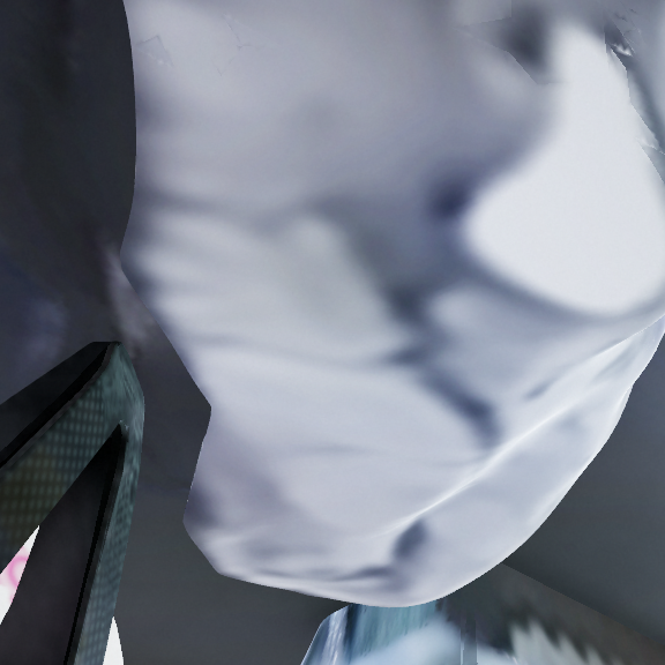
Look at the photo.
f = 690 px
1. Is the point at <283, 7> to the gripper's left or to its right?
Left
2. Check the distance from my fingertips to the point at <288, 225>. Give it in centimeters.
3.4 centimeters
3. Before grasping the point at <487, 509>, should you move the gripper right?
Yes
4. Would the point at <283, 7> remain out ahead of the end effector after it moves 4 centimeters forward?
No
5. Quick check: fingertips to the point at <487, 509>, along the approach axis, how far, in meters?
0.021 meters
